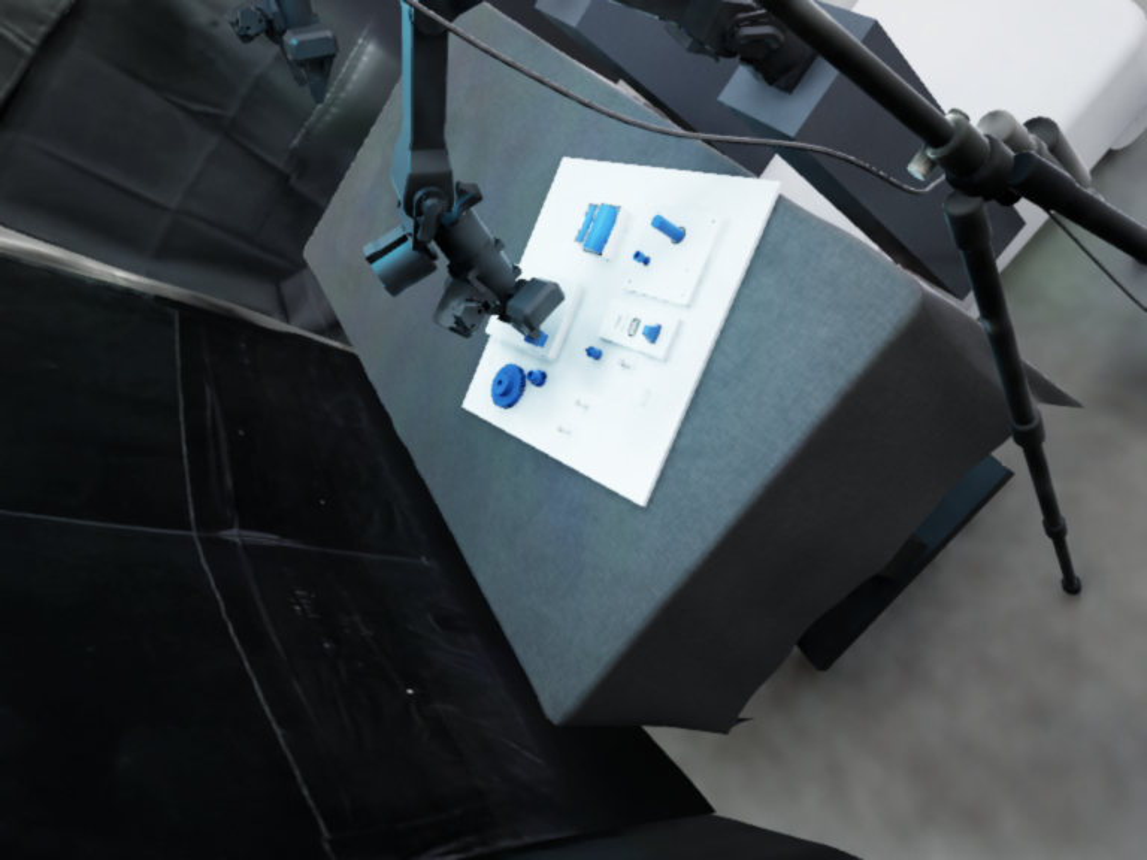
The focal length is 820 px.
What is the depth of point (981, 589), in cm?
134.5
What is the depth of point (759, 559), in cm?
89.0
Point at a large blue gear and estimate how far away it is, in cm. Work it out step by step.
Pixel: (504, 396)
Opposite edges: (501, 407), (516, 364)
Span in the image = sqrt((516 - 501)^2 + (407 - 364)^2) = 46 px
Real span ≈ 6.2 cm
Depth = focal length * real span / span in the image = 820 * 6.2 / 46 = 110.5 cm
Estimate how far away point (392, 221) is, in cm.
147.7
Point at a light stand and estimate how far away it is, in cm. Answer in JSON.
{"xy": [1025, 154], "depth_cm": 56.1}
